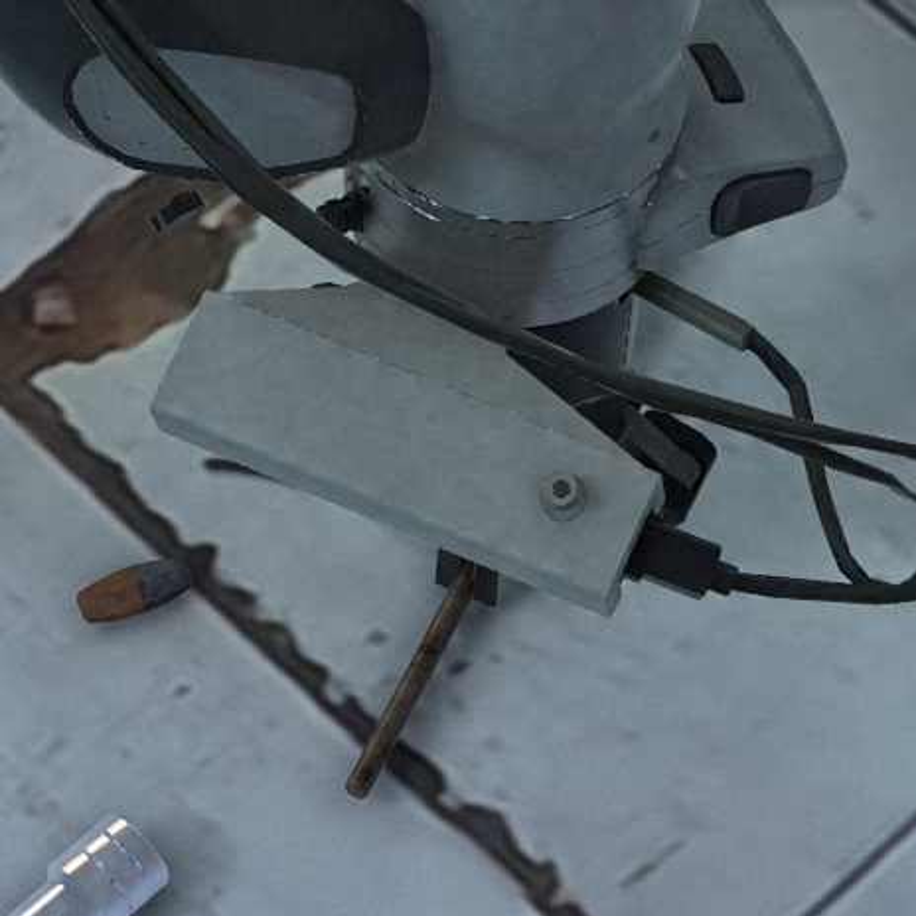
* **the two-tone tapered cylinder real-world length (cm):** 3
